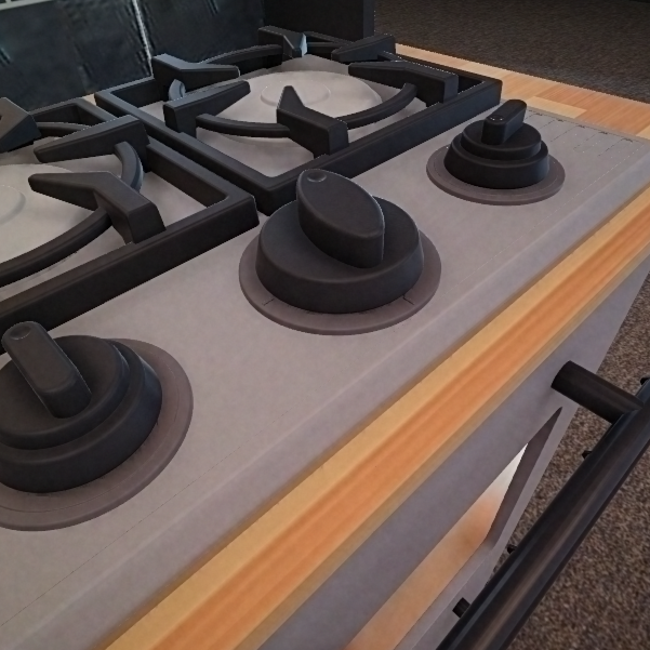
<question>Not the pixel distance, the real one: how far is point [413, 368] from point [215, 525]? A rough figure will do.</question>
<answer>2 in.</answer>
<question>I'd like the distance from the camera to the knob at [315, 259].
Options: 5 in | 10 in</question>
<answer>5 in</answer>
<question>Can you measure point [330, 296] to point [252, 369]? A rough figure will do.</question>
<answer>1 in.</answer>
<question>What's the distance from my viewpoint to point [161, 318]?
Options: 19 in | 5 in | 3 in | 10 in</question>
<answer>5 in</answer>
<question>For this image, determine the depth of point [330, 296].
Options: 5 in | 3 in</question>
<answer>5 in</answer>
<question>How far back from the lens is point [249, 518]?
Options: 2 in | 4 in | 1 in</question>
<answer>4 in</answer>
